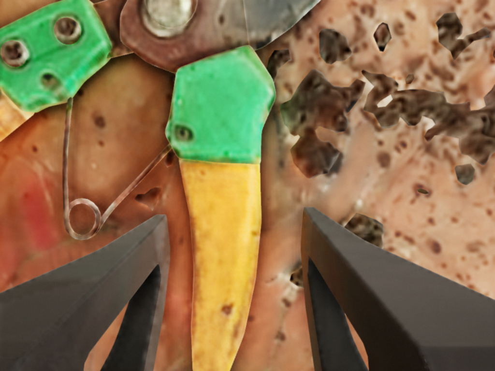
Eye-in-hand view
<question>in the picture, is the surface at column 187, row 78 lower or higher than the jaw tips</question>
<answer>Higher.</answer>
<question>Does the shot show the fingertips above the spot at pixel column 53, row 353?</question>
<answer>Yes.</answer>
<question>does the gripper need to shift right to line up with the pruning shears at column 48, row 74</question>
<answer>No.</answer>
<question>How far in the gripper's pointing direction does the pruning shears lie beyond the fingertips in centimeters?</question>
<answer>1.3 cm.</answer>
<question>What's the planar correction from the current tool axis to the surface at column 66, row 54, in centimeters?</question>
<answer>Left by 4.3 cm, up by 4.5 cm.</answer>
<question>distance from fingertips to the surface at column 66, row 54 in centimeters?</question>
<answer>6.4 cm.</answer>
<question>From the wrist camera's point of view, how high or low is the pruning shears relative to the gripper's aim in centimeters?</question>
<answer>Up by 4.0 cm.</answer>
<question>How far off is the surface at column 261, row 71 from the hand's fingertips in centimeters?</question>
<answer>4.3 cm.</answer>
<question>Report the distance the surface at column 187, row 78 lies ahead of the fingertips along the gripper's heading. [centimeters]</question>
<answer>1.1 cm.</answer>
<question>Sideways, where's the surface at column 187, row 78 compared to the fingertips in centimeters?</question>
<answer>Left by 1.2 cm.</answer>
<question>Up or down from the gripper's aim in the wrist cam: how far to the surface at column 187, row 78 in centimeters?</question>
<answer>Up by 4.0 cm.</answer>
